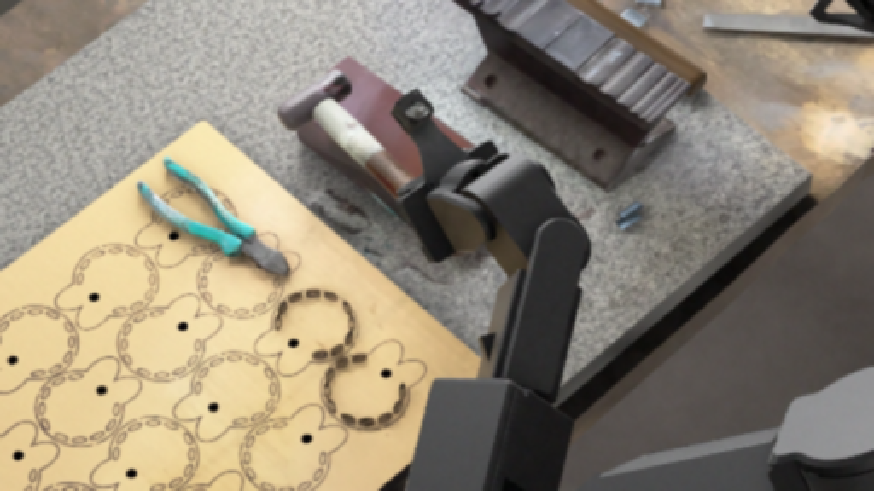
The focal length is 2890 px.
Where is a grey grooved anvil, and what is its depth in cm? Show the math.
Pixel: (541, 72)
Edge pixels: (474, 21), (657, 144)
Size in the image = √((657 − 474)² + (144 − 21)²) = 220 px
Physical size ≈ 21.0 cm
Distance from the camera = focal length × physical size ÷ size in the image = 2890 × 21.0 ÷ 220 = 275.9 cm
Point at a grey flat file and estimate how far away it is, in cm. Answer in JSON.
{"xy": [755, 23], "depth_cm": 282.0}
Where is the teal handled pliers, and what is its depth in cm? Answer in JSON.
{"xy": [270, 258], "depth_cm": 261.5}
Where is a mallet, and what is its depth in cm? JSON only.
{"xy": [301, 111], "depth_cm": 259.7}
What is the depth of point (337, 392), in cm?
254.7
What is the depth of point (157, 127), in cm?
274.4
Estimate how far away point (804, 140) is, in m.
2.745
